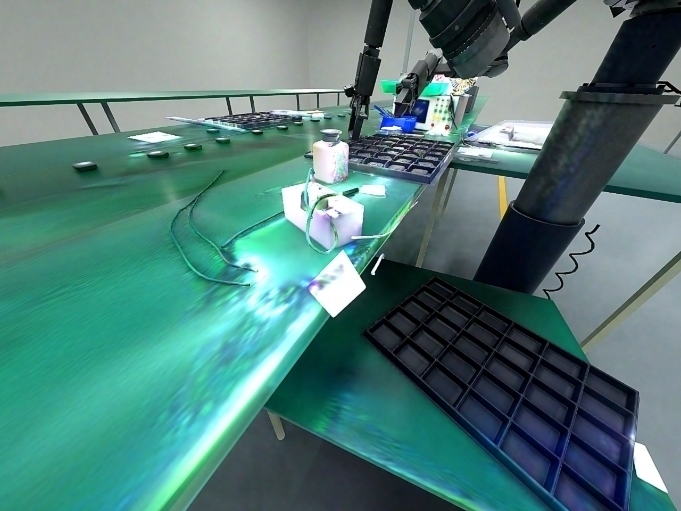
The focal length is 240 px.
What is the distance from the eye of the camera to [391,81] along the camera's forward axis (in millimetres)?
1078

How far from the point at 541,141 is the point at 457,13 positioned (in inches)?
49.01

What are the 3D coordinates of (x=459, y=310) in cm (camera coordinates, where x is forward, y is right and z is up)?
(64.4, 32.7, -14.9)

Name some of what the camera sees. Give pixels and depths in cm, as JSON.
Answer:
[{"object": "greenish-grey cable", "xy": [335, 232], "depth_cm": 29.4}, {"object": "white paper", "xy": [335, 291], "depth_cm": 25.8}, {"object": "black tray", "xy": [561, 420], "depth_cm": 44.4}]

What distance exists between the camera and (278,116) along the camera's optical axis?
4.559 ft

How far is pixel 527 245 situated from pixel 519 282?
0.132 metres

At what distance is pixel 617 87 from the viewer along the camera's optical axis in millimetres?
465

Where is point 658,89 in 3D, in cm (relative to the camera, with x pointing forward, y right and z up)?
(45.1, 61.1, 31.9)

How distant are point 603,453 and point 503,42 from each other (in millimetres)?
669

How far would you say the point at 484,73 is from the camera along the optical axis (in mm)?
958

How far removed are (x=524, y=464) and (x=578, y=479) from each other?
0.073m

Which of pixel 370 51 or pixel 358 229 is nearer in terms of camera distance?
pixel 358 229

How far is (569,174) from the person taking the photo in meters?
0.554

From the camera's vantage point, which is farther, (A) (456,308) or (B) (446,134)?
(B) (446,134)

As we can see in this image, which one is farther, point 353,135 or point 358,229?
point 353,135

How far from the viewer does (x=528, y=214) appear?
64.5cm

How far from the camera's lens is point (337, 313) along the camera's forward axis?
23.7 centimetres

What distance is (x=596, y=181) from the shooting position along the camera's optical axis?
54.4 cm
